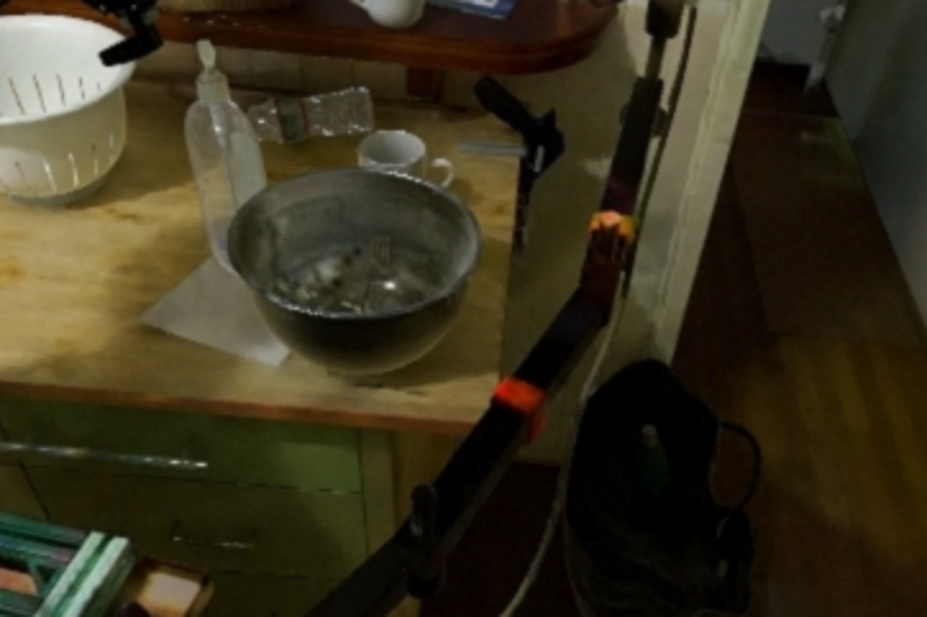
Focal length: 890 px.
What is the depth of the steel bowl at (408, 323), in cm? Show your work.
Physical size ~ 25.2 cm
Edges: (230, 220), (463, 306)
Size in the image = sqrt((463 - 230)**2 + (306 - 220)**2) = 248 px
Distance from the camera = focal length * physical size / size in the image = 890 * 25.2 / 248 = 90.4 cm
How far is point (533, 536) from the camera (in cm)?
194.4
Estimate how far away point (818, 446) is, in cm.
220.5
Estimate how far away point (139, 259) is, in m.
1.066
